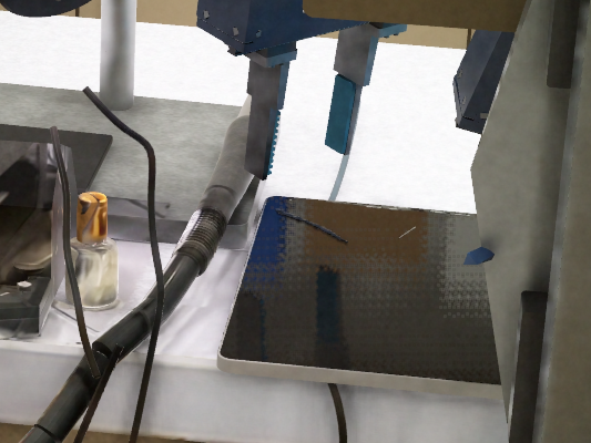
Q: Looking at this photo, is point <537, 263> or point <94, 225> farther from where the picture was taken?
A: Point <94, 225>.
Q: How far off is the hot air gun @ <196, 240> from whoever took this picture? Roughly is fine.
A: 1.23 m.
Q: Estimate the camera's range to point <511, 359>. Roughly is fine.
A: 0.60 m.
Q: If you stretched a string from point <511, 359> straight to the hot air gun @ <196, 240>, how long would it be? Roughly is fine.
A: 0.64 m.
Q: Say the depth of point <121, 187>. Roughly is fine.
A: 1.35 m.
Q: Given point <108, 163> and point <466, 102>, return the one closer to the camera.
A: Point <466, 102>.
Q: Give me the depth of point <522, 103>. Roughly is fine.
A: 0.58 m.
